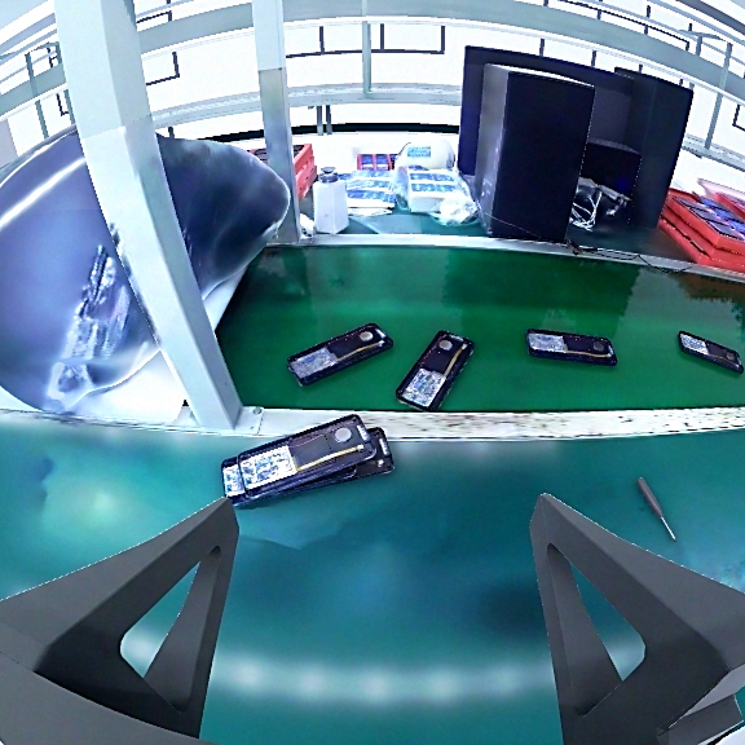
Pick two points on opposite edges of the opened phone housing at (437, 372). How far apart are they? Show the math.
True size ≈ 5.6 cm
Edge pixels: (417, 360), (453, 382)
Size in pixels = √((453 - 417)² + (382 - 360)²) = 42 px
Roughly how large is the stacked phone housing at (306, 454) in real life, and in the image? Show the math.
True size ≈ 13.5 cm
Edge pixels: (242, 478), (368, 433)
Size in pixels = √((368 - 242)² + (478 - 433)²) = 134 px
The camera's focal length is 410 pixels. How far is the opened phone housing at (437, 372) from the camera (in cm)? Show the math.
Distance = focal length · true size / size in pixels = 410 · 5.6 / 42 = 54.7 cm
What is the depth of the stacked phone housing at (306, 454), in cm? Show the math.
Distance = focal length · true size / size in pixels = 410 · 13.5 / 134 = 41.3 cm
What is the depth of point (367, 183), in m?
0.955
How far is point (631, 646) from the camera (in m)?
0.267
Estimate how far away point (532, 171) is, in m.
0.666
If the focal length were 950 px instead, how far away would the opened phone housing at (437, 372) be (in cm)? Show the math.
Distance = focal length · true size / size in pixels = 950 · 5.6 / 42 = 126.7 cm
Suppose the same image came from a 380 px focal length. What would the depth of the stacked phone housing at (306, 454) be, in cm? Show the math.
Distance = focal length · true size / size in pixels = 380 · 13.5 / 134 = 38.3 cm
